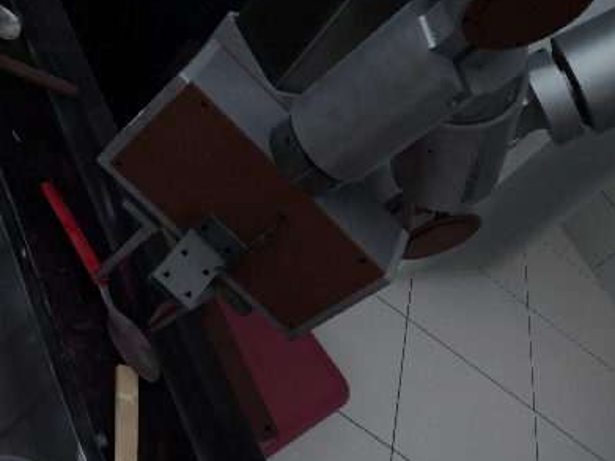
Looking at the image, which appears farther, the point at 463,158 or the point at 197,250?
the point at 463,158

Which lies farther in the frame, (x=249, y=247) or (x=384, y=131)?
(x=249, y=247)

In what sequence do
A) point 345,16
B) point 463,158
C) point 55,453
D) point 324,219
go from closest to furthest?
point 324,219 → point 463,158 → point 55,453 → point 345,16

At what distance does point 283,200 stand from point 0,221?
328 mm

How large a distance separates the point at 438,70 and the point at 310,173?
0.087 m

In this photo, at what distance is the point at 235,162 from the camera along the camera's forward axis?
0.435 m

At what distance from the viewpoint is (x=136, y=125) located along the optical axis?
439 millimetres

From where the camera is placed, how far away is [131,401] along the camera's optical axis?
23.89 inches

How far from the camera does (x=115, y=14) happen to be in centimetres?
162.6

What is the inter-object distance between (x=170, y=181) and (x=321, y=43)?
56.8 cm

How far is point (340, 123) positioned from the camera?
0.400m

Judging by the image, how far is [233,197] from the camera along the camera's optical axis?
44.8cm

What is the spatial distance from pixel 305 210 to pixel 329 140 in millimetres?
47

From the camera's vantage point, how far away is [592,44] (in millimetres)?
627

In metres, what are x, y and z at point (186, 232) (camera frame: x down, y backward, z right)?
(0.001, -0.473, -0.067)

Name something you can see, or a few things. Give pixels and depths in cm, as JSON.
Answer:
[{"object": "red handled spoon", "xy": [137, 343], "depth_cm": 65.1}, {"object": "beige handled fork", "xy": [121, 447], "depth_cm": 57.9}]

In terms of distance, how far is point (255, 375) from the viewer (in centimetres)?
199.4

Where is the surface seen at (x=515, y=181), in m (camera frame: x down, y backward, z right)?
(-0.130, -2.334, 0.551)
